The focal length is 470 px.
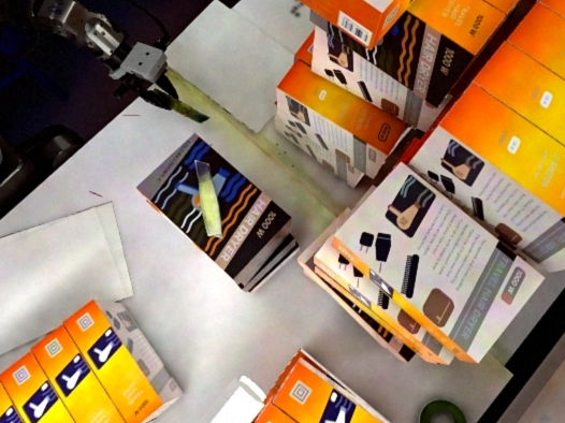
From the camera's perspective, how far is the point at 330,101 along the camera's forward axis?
0.65 metres

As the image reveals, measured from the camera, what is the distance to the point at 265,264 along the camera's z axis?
2.319ft

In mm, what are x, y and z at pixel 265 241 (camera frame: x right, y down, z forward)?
(-22, 38, 610)

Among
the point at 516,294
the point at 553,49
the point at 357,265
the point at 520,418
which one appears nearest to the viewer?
the point at 553,49

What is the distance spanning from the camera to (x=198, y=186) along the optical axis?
63.4cm

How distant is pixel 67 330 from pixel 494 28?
0.67 metres

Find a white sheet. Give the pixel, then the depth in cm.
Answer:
(48, 260), 83.2 cm

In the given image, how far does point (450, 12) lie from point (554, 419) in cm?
52.0

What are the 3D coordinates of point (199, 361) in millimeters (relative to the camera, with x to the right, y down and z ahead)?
(-137, 247, 780)

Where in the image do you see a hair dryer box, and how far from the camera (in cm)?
(419, 235), 48.0 cm

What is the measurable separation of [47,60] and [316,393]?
1756 mm

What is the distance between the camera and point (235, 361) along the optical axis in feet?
2.55

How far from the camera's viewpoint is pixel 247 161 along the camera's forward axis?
2.835 ft

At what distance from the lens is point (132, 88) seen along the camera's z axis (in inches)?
30.80

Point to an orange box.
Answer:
[56, 351]

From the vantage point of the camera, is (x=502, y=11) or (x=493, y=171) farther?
(x=502, y=11)

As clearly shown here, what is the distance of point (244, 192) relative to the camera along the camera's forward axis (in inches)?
24.79

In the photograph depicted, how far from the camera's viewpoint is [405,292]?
1.530 ft

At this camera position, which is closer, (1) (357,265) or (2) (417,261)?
(2) (417,261)

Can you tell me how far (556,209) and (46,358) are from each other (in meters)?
0.68
